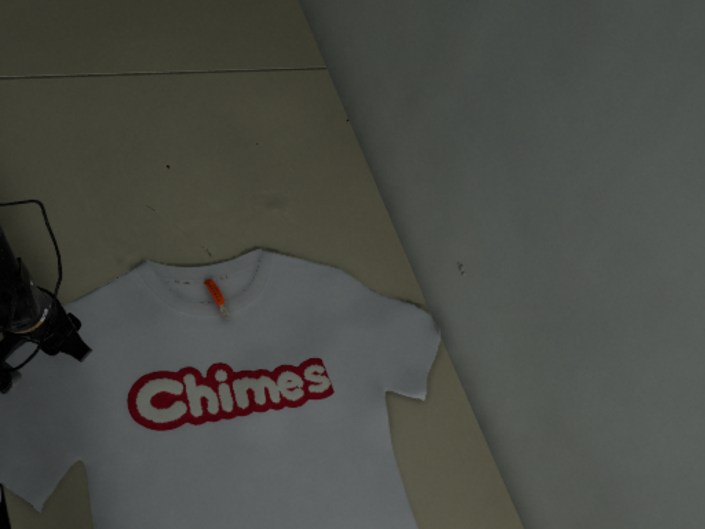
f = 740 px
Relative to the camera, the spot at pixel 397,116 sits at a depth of 128 cm.
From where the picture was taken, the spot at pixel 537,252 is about 104 cm away.
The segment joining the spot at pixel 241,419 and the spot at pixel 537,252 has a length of 48 cm.
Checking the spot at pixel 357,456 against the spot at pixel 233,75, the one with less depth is the spot at pixel 357,456.
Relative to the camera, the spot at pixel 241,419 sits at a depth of 105 cm.
